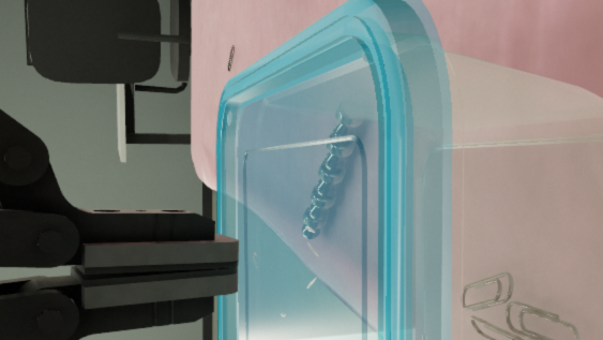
Q1. Report the depth value at point (x=15, y=126). (in cm)
A1. The depth is 15.5 centimetres.

Q2. What's the z-distance of point (x=61, y=309) from the camera in cm?
A2. Looks like 16.0 centimetres.

Q3. Has point (x=11, y=336) got more than 10 centimetres of space between it and the camera?
A3. yep

Q4. What depth does the camera see point (x=148, y=297) at in cm?
A4. It's 16.8 centimetres away.

